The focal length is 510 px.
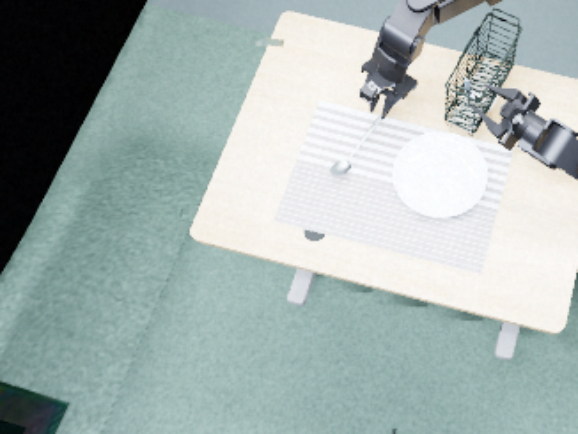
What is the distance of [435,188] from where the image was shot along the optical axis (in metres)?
1.08

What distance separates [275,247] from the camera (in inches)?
44.11

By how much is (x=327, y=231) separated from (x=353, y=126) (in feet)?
0.83

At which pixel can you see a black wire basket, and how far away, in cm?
(458, 117), 113.9 cm

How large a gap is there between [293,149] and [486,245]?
0.47 meters

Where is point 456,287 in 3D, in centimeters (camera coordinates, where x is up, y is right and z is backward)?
(-13.4, 32.9, -98.5)

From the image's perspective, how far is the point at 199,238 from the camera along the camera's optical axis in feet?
3.84

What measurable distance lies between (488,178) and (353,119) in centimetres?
32.8

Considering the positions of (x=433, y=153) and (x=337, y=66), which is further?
(x=337, y=66)

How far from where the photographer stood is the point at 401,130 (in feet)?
3.83

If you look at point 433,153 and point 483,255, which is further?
point 433,153

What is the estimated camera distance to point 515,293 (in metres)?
0.95

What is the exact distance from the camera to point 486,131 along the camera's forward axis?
1117 mm

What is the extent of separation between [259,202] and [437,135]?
1.332ft

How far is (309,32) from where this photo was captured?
1333mm

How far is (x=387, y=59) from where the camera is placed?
3.375 ft

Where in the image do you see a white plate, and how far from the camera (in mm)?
(438,174), 1095 mm

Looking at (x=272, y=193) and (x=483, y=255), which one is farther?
(x=272, y=193)

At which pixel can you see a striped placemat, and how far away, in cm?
[351,208], 111.4 cm

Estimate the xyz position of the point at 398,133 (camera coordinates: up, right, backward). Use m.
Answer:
(0.186, 0.241, -1.164)
